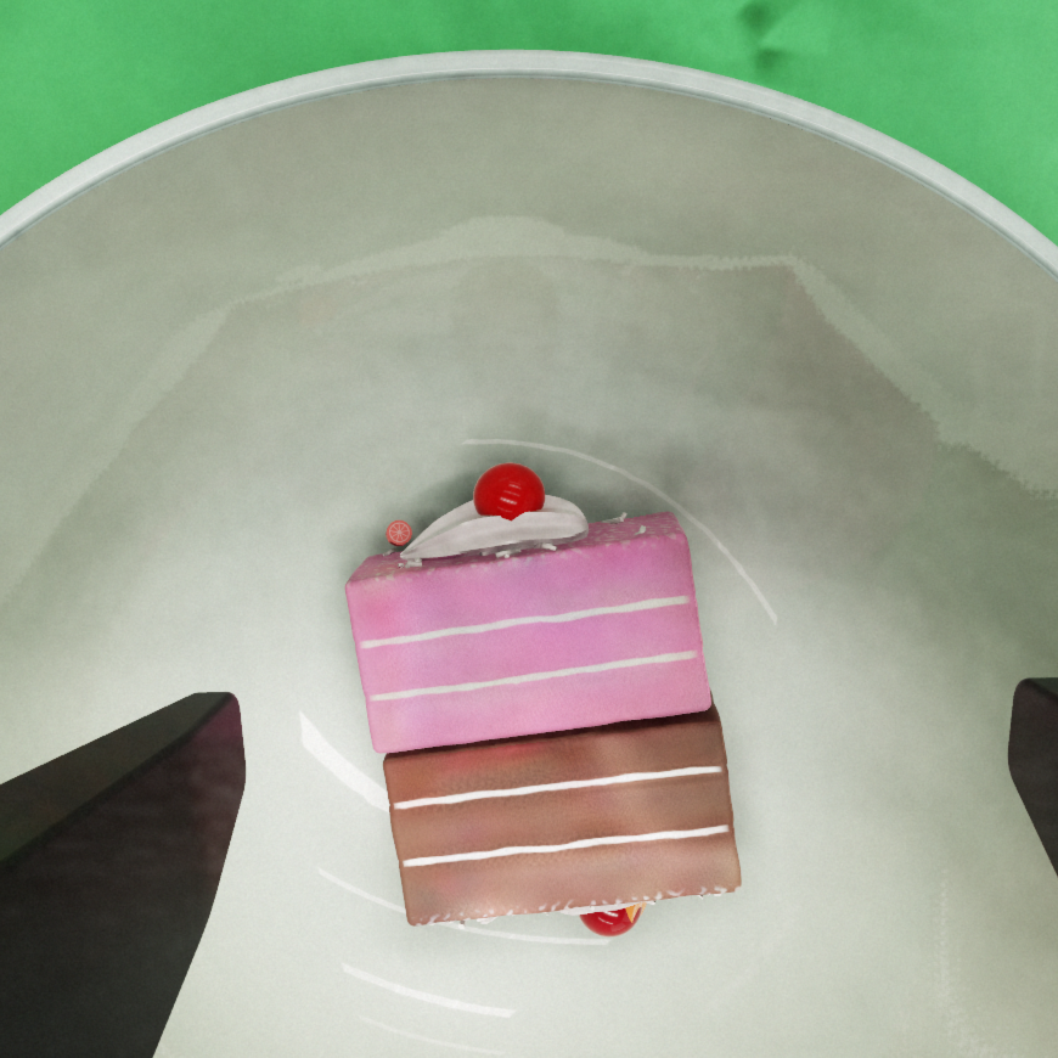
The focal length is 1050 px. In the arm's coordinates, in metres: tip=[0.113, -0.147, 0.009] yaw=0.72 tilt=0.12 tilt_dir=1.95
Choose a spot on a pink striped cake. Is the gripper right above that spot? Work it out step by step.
Pink striped cake: pixel (510, 600)
Spot straight below the gripper: (567, 557)
Offset right in the image ≈ -0.010 m
Offset up in the image ≈ -0.007 m
Image right, in the arm's axes = (cos(yaw), sin(yaw)) = (cos(0.72), sin(0.72)) = (0.752, 0.659)
Image up, in the arm's axes = (-sin(yaw), cos(yaw)) = (-0.659, 0.752)
Move = offset right · image right + offset up · image up = -0.010 · (0.752, 0.659) + (-0.007) · (-0.659, 0.752) = (-0.003, -0.012) m
Target = tip + move = (0.113, -0.147) + (-0.003, -0.012) = (0.110, -0.159) m
Distance to move = √((-0.003)² + (-0.012)²) = 0.012 m
Lined up (within 0.02 m)? 0.012 < 0.02, so yes
